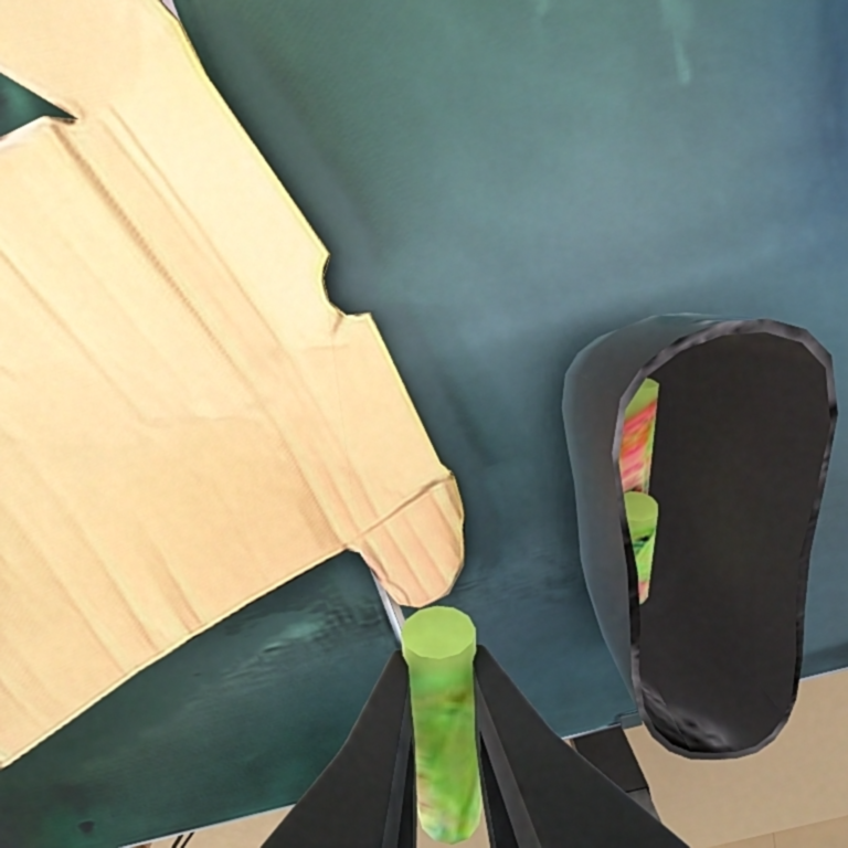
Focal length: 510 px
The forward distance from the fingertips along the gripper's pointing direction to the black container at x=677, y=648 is 7.1 centimetres.
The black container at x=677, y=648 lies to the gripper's right.
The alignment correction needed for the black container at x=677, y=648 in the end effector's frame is 9.6 centimetres to the right and 6.1 centimetres down.
